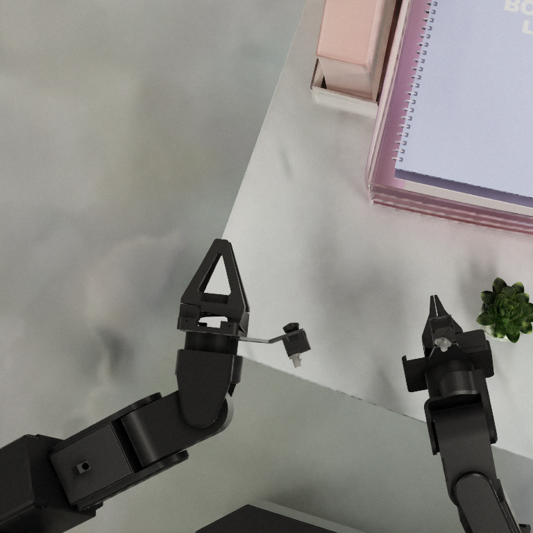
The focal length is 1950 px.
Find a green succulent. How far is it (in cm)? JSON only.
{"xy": [504, 315], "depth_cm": 236.0}
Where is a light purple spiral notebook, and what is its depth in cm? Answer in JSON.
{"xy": [493, 90], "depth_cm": 218.5}
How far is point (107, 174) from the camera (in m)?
3.21
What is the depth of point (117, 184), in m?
3.21
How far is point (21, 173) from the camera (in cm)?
321.2
